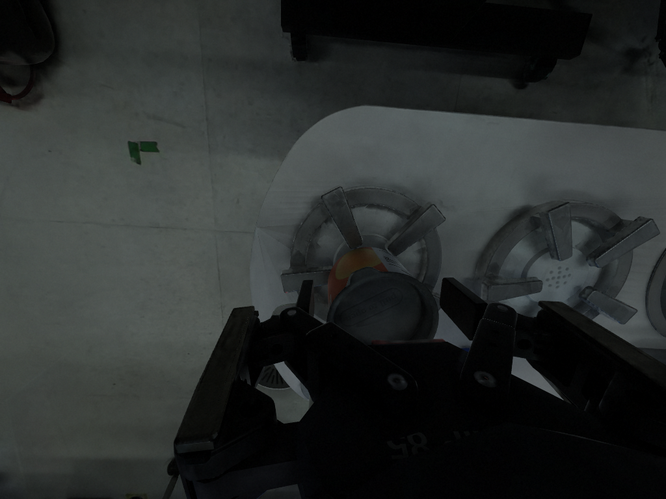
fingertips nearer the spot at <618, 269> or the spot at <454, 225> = spot at <454, 225>
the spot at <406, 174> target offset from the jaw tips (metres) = 0.03 to the right / 0.08 up / 0.05 forward
